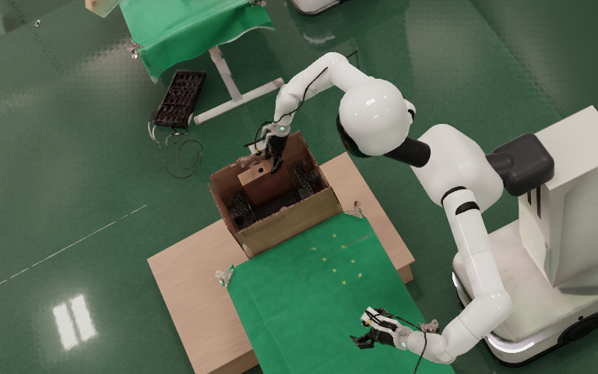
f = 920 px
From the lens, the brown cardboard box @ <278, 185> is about 12.1 feet away.
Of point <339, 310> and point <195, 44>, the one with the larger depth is point <195, 44>.
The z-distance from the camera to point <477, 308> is 8.6 feet.
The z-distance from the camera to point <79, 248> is 15.4 feet.
